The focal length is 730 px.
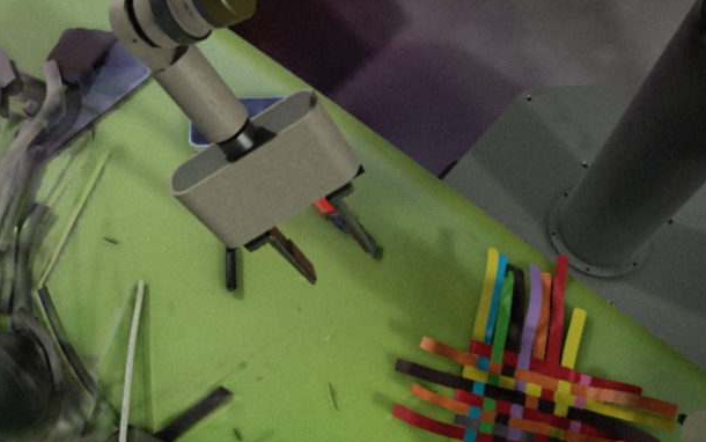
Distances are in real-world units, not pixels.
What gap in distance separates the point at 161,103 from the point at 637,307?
891 mm

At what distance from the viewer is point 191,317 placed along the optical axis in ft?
2.797

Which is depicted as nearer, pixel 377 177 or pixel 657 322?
pixel 377 177

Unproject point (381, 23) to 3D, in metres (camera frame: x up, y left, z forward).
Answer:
(0.548, -0.079, 2.041)

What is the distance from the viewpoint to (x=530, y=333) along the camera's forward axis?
848 millimetres

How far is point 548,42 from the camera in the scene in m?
2.032

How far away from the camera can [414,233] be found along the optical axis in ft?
2.986

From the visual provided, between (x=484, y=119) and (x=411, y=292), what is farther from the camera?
(x=484, y=119)

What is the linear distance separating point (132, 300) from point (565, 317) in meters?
0.510

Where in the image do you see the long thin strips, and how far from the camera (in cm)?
[14, 206], 89.7 cm

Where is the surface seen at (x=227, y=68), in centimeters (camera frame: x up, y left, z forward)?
(20.9, 17.3, 101.0)

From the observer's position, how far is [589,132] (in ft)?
4.844

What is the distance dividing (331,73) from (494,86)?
0.436 metres

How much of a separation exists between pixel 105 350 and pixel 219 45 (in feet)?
1.470

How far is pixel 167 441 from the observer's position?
2.587ft

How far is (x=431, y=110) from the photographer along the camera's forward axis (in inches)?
75.57

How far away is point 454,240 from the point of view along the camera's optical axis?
908 mm

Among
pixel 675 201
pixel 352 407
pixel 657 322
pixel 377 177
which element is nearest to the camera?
pixel 352 407

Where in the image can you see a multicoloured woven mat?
[551,384]
